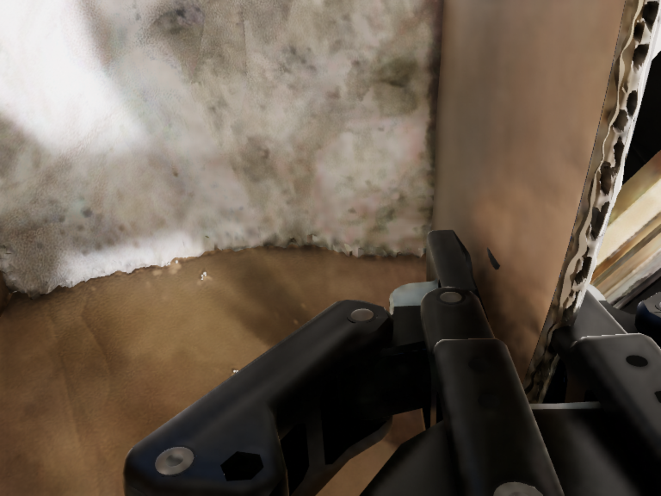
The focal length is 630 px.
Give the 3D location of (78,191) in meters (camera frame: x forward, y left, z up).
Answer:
(0.226, 0.090, 0.020)

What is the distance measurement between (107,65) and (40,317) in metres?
0.102

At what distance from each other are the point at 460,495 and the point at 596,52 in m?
0.066

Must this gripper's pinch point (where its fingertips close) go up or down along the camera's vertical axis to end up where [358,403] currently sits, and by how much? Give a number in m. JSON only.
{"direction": "down", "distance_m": 0.027}

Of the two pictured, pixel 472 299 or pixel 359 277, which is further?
pixel 359 277

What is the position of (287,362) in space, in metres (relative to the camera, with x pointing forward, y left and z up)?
(0.109, 0.007, -0.020)

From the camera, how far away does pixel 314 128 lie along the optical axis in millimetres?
230

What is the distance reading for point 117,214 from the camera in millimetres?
229

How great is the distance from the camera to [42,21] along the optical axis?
0.752 ft

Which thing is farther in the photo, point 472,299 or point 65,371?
point 65,371

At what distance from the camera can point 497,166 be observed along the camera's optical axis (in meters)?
0.146

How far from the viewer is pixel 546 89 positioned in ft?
0.376

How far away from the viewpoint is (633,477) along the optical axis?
84 millimetres

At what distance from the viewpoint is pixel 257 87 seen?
0.236m

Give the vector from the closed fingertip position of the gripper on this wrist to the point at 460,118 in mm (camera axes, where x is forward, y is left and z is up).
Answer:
(8, -1, 41)

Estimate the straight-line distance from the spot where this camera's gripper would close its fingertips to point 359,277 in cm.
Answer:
5.7

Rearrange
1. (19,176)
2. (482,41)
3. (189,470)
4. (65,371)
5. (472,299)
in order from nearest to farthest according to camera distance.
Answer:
(189,470)
(472,299)
(482,41)
(65,371)
(19,176)

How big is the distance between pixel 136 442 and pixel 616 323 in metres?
0.126

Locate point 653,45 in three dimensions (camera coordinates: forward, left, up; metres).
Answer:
(0.084, -0.043, 0.027)

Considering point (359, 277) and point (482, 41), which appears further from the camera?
point (359, 277)

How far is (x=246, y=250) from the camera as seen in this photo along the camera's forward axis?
23.7cm

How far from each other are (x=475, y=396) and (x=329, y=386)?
46 millimetres

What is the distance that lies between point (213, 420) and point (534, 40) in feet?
0.294

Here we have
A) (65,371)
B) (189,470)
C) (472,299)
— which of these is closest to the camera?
(189,470)

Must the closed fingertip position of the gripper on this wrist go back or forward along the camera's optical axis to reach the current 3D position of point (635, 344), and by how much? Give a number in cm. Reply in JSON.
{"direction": "back", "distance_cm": 7.1}

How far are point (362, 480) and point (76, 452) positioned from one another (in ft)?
0.255

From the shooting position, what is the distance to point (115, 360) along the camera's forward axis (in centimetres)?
19.7
